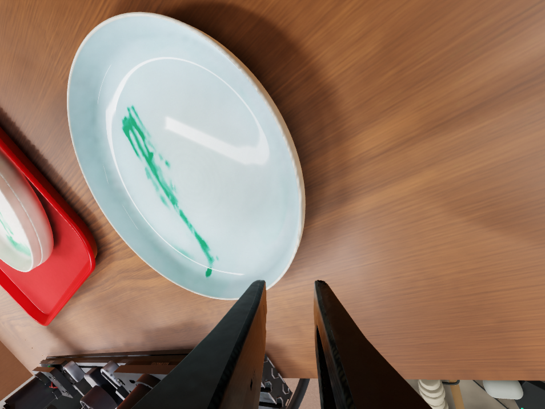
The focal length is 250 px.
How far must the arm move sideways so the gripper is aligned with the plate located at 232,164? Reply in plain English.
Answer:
I'd say 0.04 m left.
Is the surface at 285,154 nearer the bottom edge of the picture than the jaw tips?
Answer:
No.
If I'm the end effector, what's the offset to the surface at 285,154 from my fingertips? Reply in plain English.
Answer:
You'd move 0.00 m left, 0.04 m up and 0.07 m forward.
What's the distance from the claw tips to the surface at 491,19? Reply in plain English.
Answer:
Around 0.13 m, I'd say.
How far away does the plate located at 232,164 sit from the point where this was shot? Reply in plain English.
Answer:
0.16 m or so.
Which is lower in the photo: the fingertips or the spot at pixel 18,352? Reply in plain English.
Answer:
The spot at pixel 18,352 is lower in the photo.
